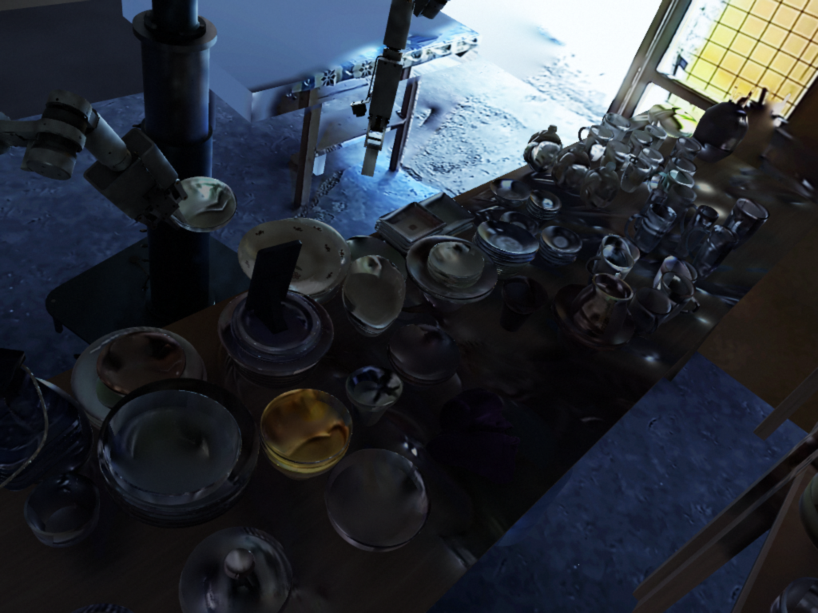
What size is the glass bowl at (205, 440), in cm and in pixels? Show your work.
True size ≈ 17.5 cm
Opposite edges: (103, 447), (241, 447)
Apparent size = 241 - 103 = 138 px
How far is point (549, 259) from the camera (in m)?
1.571
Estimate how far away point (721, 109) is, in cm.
205.4
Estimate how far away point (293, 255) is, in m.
1.079
